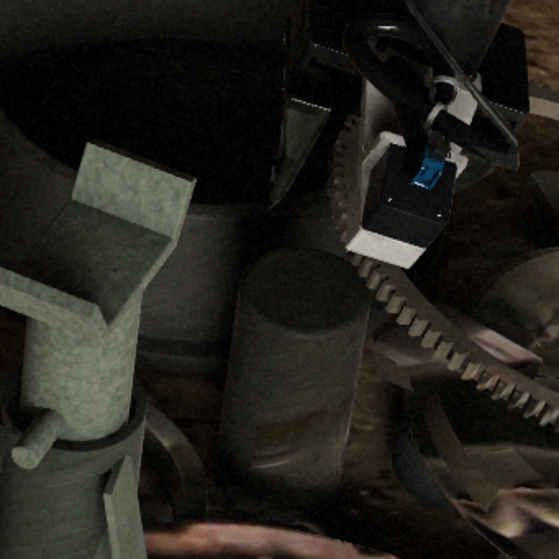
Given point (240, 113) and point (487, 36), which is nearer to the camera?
point (487, 36)

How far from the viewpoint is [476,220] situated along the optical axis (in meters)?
1.782

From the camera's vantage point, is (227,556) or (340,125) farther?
(340,125)

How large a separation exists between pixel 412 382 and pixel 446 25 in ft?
0.557

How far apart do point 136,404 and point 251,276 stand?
28.1 cm

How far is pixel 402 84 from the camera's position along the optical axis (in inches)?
58.87

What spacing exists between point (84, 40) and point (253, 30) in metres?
0.084

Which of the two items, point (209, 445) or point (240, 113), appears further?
point (240, 113)

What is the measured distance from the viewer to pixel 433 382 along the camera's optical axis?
1.610 m

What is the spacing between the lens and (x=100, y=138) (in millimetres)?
1784

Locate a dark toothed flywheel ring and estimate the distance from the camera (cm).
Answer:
(482, 366), 154.8 cm

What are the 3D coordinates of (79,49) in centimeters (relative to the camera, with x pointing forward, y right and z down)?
(183.0, -9.8, -11.3)

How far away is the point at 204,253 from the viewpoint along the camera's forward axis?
1652 millimetres

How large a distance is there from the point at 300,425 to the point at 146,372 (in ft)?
0.399

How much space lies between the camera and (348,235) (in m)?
1.520

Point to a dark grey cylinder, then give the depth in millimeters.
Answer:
(297, 369), 1562 millimeters

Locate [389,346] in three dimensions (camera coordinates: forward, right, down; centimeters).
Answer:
(160.5, 4.7, 2.9)

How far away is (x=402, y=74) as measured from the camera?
59.30 inches

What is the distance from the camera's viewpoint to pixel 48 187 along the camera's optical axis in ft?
5.430
